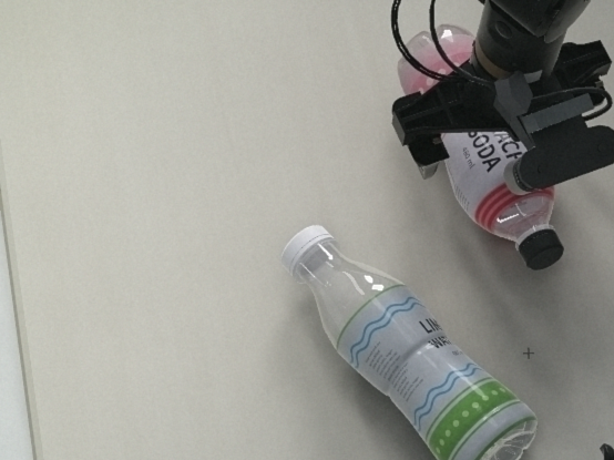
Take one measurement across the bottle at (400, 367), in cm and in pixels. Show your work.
True size ≈ 6.3 cm
Edge pixels: (378, 390), (441, 327)
Apparent size = √((441 - 378)² + (390 - 327)²) = 89 px
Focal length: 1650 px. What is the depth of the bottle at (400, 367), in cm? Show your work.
Depth = focal length × true size / apparent size = 1650 × 6.3 / 89 = 116.8 cm
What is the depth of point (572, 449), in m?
1.173
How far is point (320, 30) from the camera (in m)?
1.364
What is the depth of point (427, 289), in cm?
124.1
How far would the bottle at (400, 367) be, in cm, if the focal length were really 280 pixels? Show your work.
Depth = focal length × true size / apparent size = 280 × 6.3 / 89 = 19.8 cm
